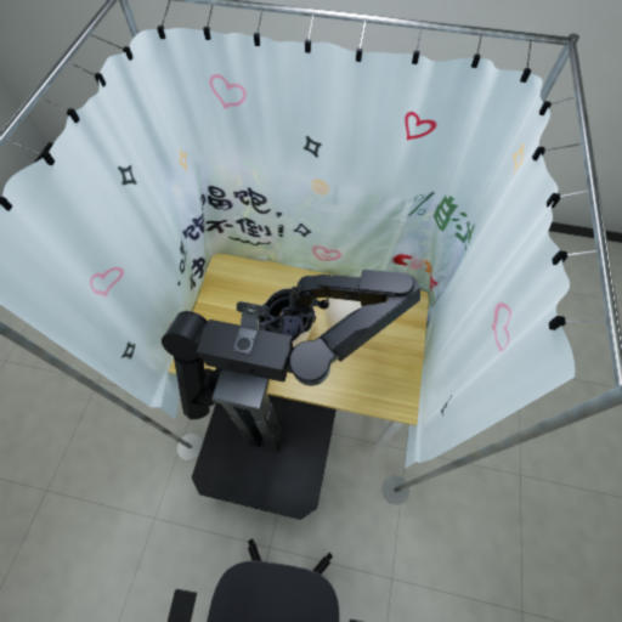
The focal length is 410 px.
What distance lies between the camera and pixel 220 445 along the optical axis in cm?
200.2

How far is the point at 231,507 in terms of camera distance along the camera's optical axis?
210.1cm

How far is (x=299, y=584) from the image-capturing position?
1.544 m

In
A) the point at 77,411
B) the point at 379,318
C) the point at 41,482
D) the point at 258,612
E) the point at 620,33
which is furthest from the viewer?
the point at 77,411

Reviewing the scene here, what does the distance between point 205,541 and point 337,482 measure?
0.707 meters

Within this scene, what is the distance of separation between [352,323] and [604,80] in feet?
6.162

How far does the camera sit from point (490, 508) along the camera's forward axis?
2.091 metres

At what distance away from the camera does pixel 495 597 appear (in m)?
1.920

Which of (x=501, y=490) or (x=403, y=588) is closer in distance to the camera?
(x=403, y=588)

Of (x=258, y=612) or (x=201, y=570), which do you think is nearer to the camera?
(x=258, y=612)

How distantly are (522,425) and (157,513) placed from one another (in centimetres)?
200.0

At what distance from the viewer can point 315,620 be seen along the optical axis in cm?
149.5

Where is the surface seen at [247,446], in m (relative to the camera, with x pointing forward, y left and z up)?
(1.999, 0.309, -0.657)

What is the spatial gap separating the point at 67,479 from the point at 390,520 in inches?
66.62

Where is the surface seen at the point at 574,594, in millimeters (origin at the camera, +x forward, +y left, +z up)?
(1922, -1227, -1323)

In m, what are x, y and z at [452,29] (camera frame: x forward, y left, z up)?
(0.958, -0.329, 0.654)

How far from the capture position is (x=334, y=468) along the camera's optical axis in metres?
2.184

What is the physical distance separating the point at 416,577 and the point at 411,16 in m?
2.640

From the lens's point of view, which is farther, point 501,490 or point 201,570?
point 501,490

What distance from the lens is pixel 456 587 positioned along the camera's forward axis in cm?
193.8

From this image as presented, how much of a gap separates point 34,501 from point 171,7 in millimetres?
2636

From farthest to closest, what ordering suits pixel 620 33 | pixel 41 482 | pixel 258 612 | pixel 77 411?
pixel 77 411
pixel 41 482
pixel 620 33
pixel 258 612

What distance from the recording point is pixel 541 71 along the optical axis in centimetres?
200.7
